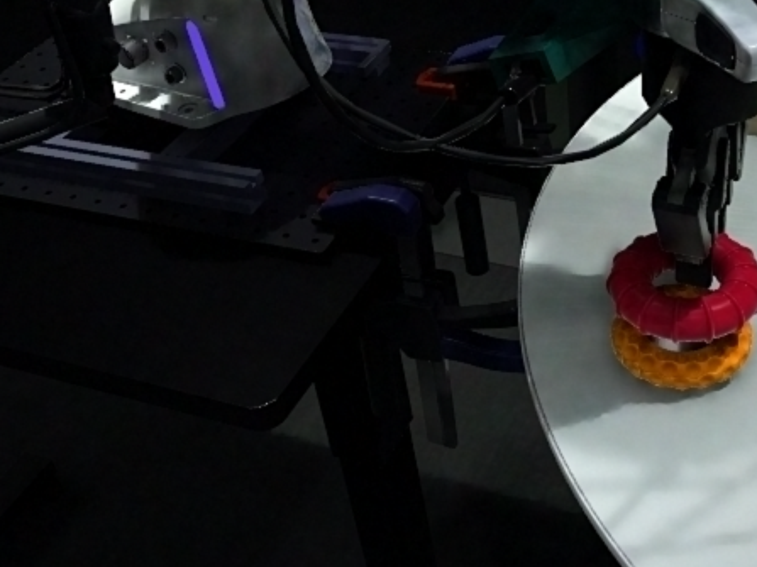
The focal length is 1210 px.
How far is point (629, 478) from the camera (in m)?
0.692
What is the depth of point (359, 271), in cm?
89.1
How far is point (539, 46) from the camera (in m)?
0.633
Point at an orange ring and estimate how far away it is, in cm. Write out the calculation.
Location: (678, 369)
Opposite edges: (613, 350), (746, 357)
Span in the image = sqrt((746 - 613)**2 + (357 - 350)**2) = 133 px
Actual span ~ 8.2 cm
Distance = focal length * actual span / span in the image = 1210 * 8.2 / 133 = 74.6 cm
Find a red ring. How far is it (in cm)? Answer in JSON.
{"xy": [627, 268], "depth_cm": 73.5}
